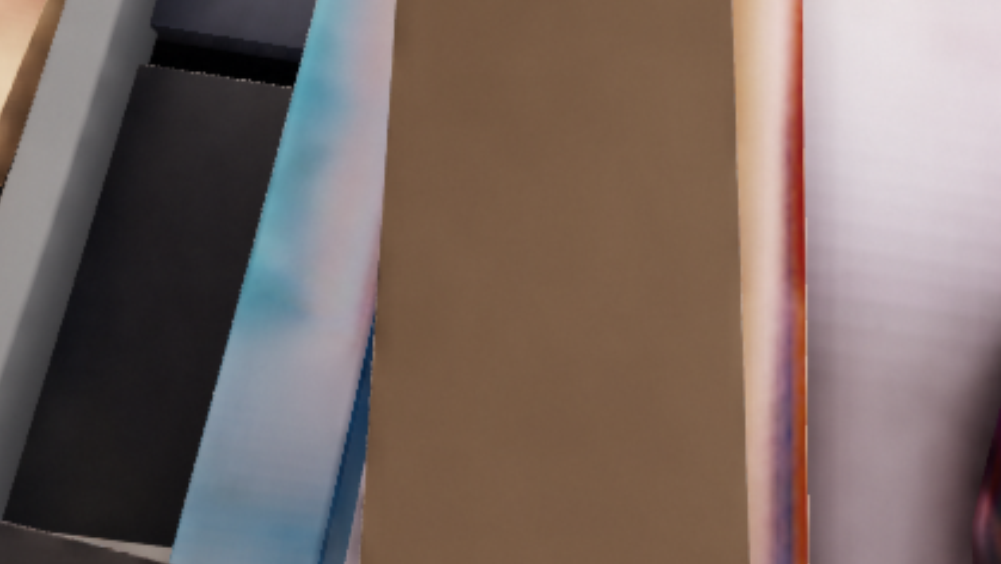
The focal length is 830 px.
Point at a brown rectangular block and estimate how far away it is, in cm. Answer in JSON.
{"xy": [541, 87], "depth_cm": 13.1}
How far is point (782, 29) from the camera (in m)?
0.152
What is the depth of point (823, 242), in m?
0.163
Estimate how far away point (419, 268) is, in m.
0.123
